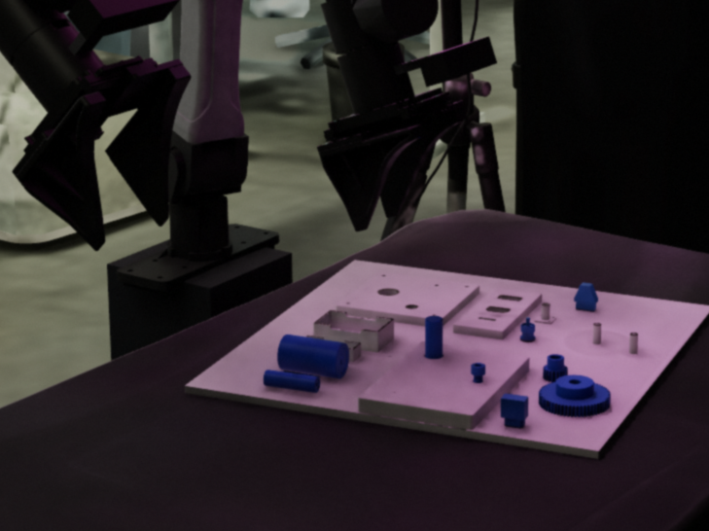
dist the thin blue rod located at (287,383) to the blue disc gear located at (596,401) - 0.27 m
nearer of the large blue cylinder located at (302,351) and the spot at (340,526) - the spot at (340,526)
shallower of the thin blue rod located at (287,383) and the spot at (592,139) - the thin blue rod located at (287,383)
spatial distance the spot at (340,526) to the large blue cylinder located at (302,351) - 0.30 m
